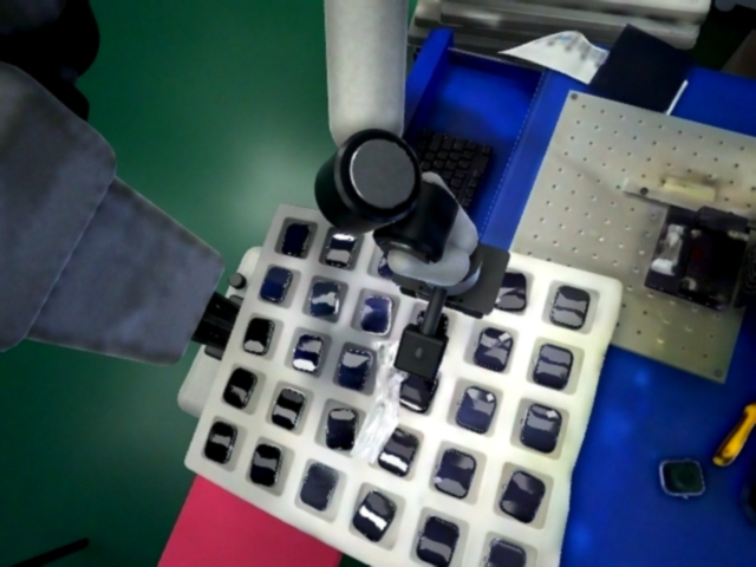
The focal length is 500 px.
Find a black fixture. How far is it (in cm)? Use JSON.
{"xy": [721, 238], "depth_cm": 61.6}
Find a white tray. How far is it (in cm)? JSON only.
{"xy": [508, 388], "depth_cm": 58.0}
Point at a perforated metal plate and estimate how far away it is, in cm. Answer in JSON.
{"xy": [593, 239], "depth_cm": 65.2}
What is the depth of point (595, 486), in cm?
58.4
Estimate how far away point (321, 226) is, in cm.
69.9
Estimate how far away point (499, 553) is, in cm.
54.1
